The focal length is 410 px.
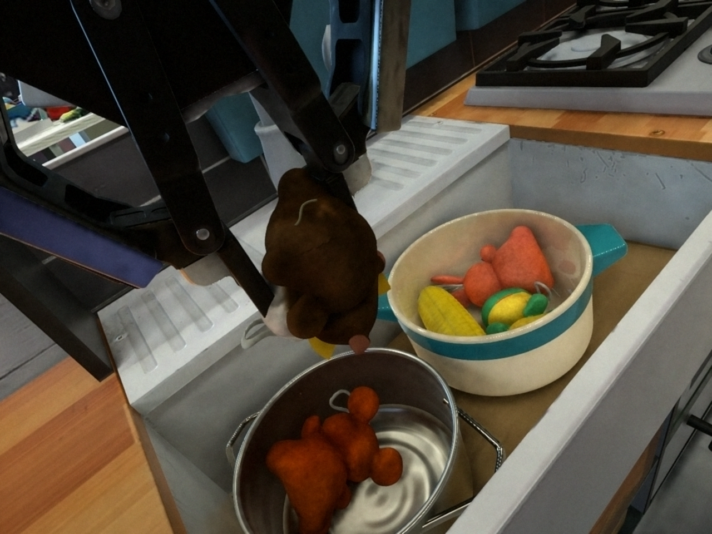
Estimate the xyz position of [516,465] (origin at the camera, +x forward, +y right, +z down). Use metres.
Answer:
(0.148, 0.058, 0.071)

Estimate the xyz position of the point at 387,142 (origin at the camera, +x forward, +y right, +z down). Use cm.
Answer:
(37.6, 2.9, -11.4)

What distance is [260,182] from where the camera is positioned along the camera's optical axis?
0.340m

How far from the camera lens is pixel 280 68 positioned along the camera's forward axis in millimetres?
103

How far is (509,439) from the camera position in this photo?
0.231 metres

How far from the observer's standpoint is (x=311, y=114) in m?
0.117

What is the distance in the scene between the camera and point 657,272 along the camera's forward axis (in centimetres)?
27.6

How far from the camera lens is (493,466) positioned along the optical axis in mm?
222

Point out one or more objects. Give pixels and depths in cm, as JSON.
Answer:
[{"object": "small orange plush toy", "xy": [346, 451], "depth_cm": 23.5}, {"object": "brown plush toy", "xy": [325, 270], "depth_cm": 12.7}]

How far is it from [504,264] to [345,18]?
0.200 meters

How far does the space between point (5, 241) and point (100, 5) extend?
207 millimetres

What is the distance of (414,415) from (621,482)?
0.132 metres

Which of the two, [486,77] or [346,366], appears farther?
[486,77]

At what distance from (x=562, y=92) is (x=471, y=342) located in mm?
222

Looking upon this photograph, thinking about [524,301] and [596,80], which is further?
[596,80]

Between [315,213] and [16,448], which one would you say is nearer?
[315,213]

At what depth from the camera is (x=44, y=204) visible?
3.67 inches

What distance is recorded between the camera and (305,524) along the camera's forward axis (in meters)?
0.212
